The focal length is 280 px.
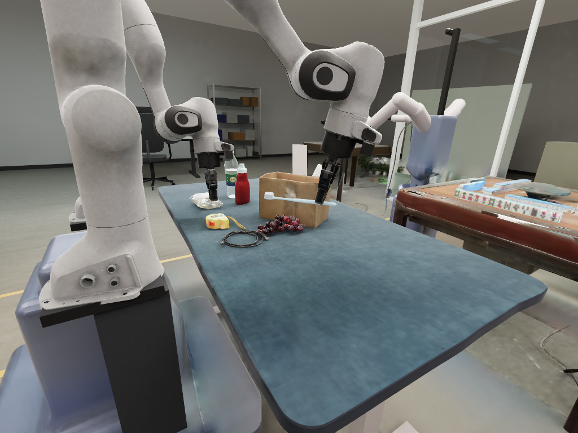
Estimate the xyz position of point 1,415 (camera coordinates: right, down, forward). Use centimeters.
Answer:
(-79.8, 55.2, 77.9)

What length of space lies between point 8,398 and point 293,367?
96.7 centimetres

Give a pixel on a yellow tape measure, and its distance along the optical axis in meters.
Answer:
[215, 220], 0.937 meters

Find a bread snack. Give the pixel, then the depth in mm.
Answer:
[205, 202], 1123 mm

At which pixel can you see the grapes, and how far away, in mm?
(270, 228), 911 mm

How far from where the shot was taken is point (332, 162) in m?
0.636

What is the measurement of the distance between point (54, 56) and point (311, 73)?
43.5cm

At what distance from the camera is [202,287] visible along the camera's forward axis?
1.926m

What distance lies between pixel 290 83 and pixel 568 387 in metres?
1.774

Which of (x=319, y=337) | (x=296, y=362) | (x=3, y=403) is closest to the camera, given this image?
(x=296, y=362)

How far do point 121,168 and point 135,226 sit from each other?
12.2cm

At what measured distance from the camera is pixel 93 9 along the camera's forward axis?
0.432 metres

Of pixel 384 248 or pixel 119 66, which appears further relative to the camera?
pixel 384 248

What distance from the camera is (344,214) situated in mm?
1132

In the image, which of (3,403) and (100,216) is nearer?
(100,216)

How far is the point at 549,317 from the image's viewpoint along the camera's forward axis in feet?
5.684

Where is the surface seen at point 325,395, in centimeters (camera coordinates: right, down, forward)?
(5.1, 24.9, 39.0)

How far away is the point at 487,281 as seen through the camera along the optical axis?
685 millimetres

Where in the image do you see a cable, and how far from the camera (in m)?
(230, 244), 0.826 m

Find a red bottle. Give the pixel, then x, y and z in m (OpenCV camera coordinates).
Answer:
[240,199], at (-0.206, -0.071, 1.196)

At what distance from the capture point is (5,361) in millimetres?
1313

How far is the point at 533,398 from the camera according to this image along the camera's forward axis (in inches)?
47.73
